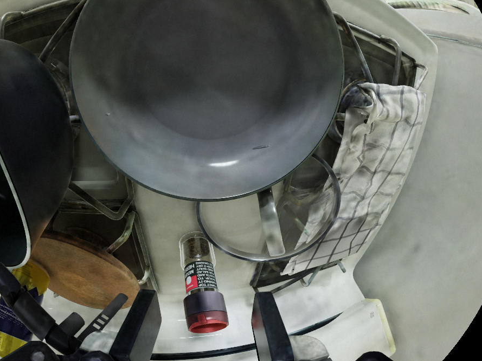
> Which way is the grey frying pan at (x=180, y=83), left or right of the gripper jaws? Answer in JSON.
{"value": "left"}
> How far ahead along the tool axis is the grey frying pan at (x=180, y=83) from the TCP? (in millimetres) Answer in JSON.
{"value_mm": 95}
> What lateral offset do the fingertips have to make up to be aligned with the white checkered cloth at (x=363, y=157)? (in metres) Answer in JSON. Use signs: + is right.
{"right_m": 0.169}
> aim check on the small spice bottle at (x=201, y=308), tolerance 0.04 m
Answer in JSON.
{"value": false}
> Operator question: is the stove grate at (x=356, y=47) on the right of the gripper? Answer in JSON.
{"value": true}
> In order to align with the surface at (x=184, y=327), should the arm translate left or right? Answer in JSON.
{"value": "left"}
